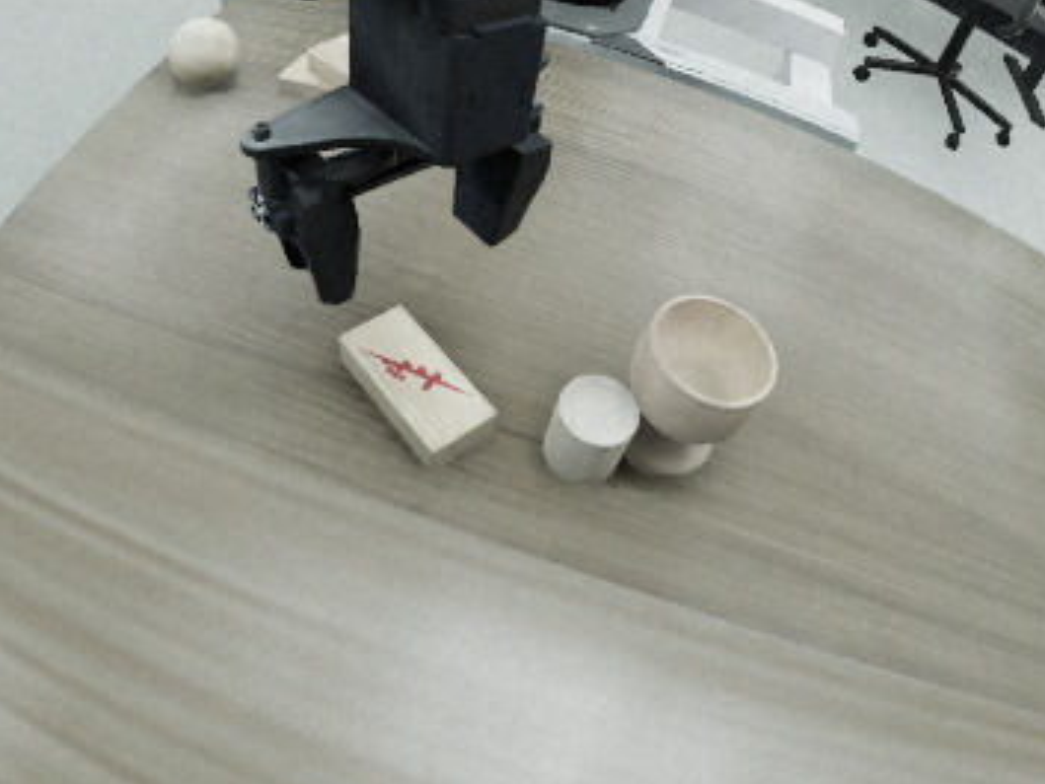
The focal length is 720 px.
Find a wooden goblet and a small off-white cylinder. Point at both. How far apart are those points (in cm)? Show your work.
Wooden goblet: pixel (703, 347), depth ≈ 25.5 cm
Small off-white cylinder: pixel (590, 400), depth ≈ 24.8 cm
Difference in the image plane ≈ 4.9 cm
Depth difference = 25.5 − 24.8 = 0.7 cm
Straight-line distance = √(difference in the image plane² + depth difference²) = √(4.9² + 0.7²) = 4.9 cm
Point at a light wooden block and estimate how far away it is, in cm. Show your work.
Pixel: (401, 374)
Opposite edges: (381, 412), (449, 358)
Span in pixels = √((449 − 381)² + (412 − 358)²) = 87 px
Real span ≈ 3.2 cm
Distance = focal length × real span ÷ span in pixels = 720 × 3.2 ÷ 87 = 26.5 cm
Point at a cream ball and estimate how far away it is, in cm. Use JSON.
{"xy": [211, 39], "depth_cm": 34.0}
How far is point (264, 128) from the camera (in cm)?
16.3
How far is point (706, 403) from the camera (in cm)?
21.9
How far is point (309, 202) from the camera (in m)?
0.177
